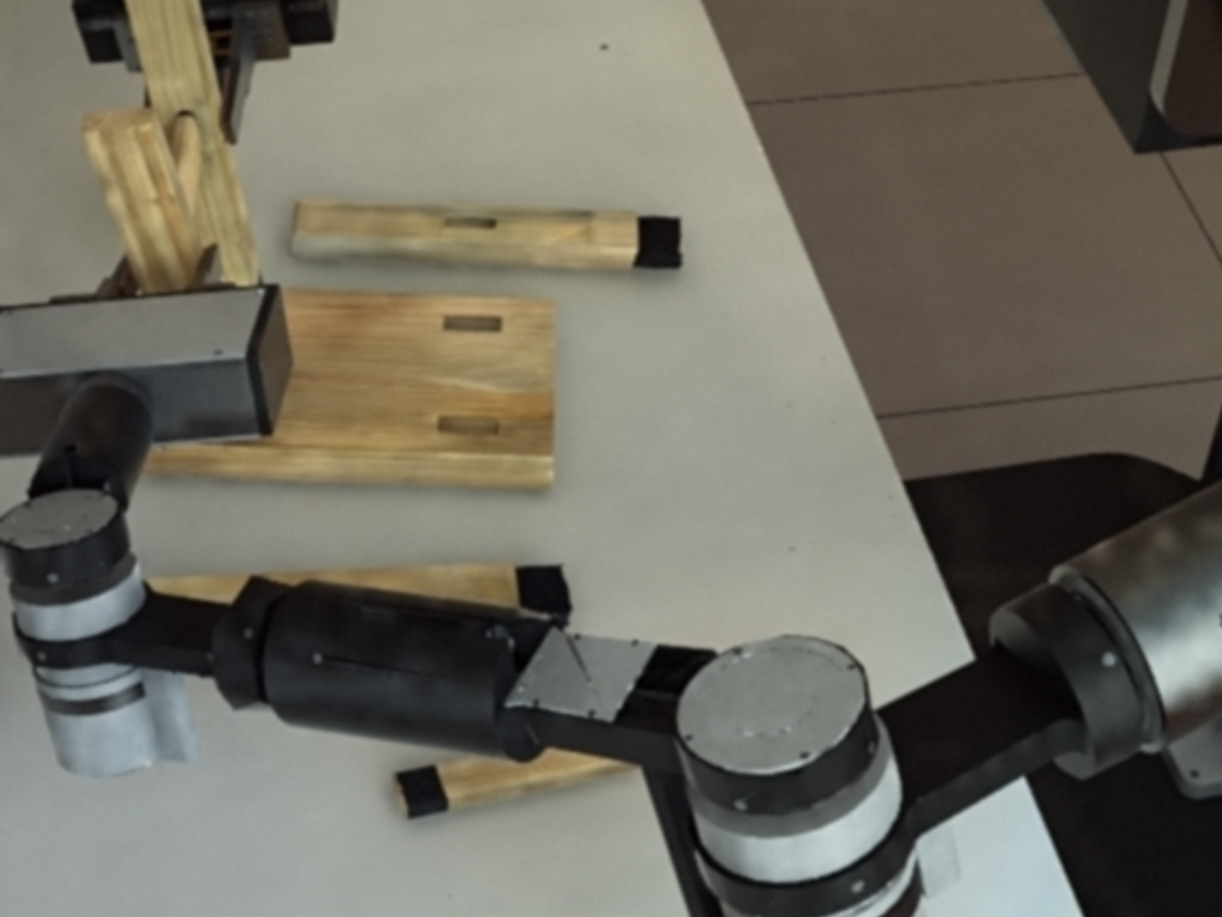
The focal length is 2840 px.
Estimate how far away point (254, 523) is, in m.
1.551
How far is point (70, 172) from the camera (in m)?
1.743
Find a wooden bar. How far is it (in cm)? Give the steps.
Location: (527, 241)
Edge pixels: (290, 228), (680, 242)
Size in pixels = √((680 - 290)² + (242 - 228)²) = 390 px
Actual size ≈ 23.3 cm
Depth = focal length × actual size / size in pixels = 2840 × 23.3 / 390 = 169.7 cm
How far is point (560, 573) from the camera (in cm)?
152.0
